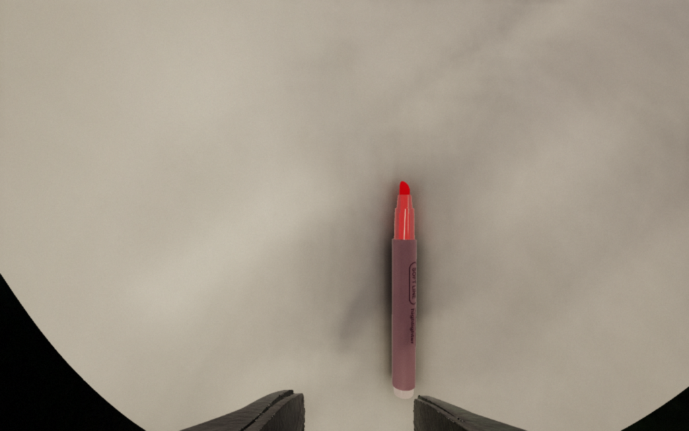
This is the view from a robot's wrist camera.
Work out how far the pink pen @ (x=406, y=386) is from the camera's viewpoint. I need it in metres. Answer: About 0.149 m
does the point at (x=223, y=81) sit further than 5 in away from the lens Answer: Yes
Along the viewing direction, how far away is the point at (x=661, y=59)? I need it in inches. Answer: About 6.6 in
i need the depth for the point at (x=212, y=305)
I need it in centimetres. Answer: About 15.6 cm
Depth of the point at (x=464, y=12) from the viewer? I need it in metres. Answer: About 0.164 m
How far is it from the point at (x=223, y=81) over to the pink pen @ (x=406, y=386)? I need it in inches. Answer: About 6.7 in
